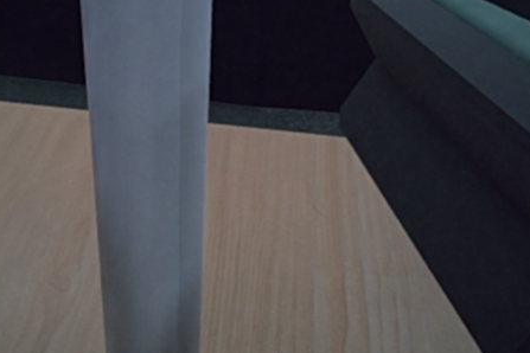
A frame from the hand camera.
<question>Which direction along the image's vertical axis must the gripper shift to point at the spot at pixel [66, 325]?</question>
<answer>down</answer>
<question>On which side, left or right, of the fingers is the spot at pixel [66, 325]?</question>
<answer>left</answer>
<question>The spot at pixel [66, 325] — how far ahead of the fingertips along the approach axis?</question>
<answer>around 22.0cm</answer>
